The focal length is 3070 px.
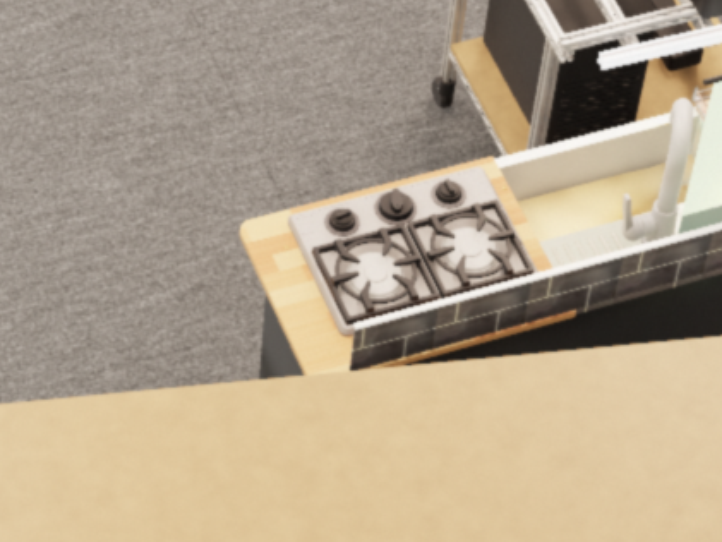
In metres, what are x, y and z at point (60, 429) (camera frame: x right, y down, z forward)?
(-0.364, 0.193, 3.727)

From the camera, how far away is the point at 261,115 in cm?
500.9

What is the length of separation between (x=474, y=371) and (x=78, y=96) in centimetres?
138.6

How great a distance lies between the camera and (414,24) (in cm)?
515.7

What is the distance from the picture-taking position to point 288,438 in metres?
3.743

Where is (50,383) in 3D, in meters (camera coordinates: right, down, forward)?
(-0.470, 0.170, 4.649)

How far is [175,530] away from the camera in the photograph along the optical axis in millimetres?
3649

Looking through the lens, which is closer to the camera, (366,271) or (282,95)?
(366,271)

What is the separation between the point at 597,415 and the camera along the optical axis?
12.458 ft

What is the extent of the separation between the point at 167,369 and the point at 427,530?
3.560ft

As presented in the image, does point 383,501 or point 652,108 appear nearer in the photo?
point 383,501

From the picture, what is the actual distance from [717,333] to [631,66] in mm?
536

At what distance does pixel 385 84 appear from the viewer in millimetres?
5069

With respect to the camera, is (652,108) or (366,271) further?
(652,108)

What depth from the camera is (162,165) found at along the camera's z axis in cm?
492.9

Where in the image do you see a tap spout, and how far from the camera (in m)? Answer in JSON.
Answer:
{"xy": [685, 110], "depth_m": 4.077}

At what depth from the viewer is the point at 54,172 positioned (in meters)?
4.904

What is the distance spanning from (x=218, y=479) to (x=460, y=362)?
1.155ft
